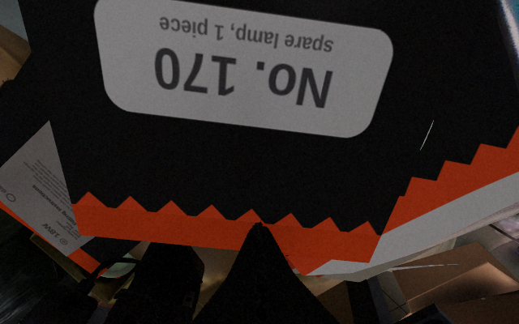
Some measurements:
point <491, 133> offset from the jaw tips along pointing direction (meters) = 0.079
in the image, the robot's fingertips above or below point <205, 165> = below
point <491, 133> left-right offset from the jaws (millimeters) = right 157
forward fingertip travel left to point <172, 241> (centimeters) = 4.0
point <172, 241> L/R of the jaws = left
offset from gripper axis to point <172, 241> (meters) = left 0.052, down 0.043
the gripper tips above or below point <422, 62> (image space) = below
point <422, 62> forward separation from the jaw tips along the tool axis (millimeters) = 39
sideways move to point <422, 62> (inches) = right 2.8
